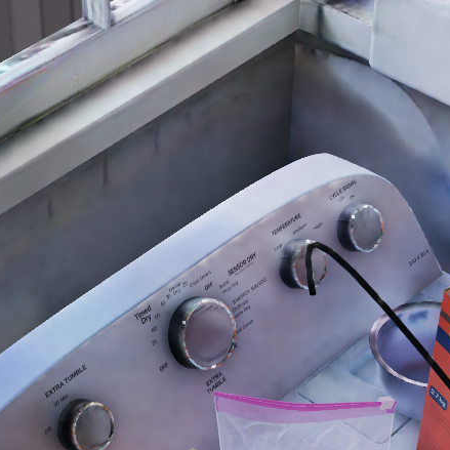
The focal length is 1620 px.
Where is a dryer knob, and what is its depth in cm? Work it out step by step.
Pixel: (81, 427)
Endpoints: (57, 426), (113, 426)
Apparent size = 113 − 57 = 56 px
Real size ≈ 5.2 cm
Depth = focal length × real size / apparent size = 1620 × 5.2 / 56 = 150.4 cm
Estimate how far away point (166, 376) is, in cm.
153.2
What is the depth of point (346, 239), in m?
1.673
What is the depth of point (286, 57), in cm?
199.0
